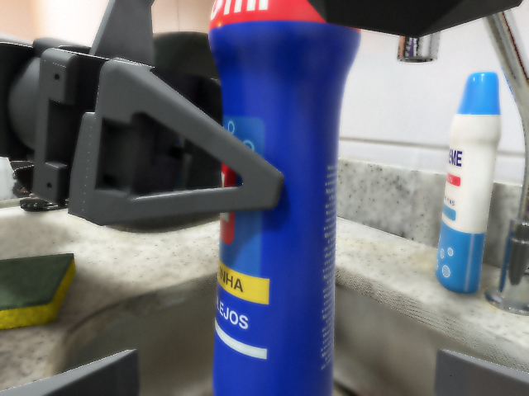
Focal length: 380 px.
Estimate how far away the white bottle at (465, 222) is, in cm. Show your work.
True size ≈ 16.7 cm
Endpoints: (457, 293), (478, 114)
Apparent size = √((478 − 457)² + (293 − 114)²) = 180 px
Depth = focal length × true size ÷ apparent size = 380 × 16.7 ÷ 180 = 35.3 cm
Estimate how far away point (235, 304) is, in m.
0.169
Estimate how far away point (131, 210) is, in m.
0.155
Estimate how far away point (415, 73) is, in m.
0.489
